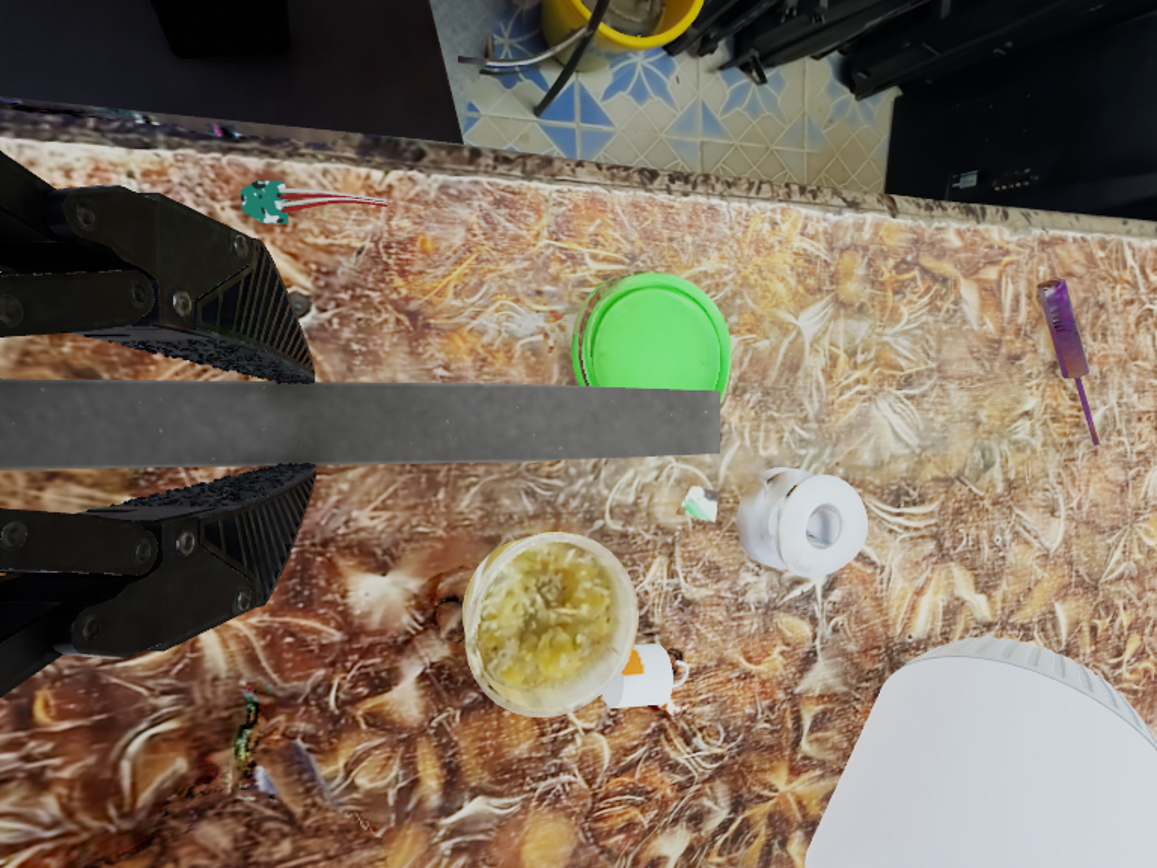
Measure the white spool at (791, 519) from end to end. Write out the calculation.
Actual span ≈ 6.2 cm
Edges: (738, 506), (866, 538)
Span in pixels = √((866 - 738)² + (538 - 506)²) = 132 px
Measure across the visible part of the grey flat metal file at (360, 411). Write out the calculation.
Actual span ≈ 2.5 cm
Edges: (360, 383), (360, 464)
Span in pixels = 464 - 383 = 81 px
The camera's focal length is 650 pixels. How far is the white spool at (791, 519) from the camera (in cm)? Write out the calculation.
Distance = focal length · actual span / span in pixels = 650 · 6.2 / 132 = 30.5 cm
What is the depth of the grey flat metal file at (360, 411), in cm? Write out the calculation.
Distance = focal length · actual span / span in pixels = 650 · 2.5 / 81 = 20.1 cm
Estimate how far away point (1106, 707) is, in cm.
27.7
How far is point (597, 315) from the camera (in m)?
0.28
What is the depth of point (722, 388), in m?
0.31
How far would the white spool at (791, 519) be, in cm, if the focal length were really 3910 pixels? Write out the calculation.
Distance = focal length · actual span / span in pixels = 3910 · 6.2 / 132 = 183.7 cm
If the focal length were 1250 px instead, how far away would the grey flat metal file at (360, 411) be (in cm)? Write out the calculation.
Distance = focal length · actual span / span in pixels = 1250 · 2.5 / 81 = 38.6 cm
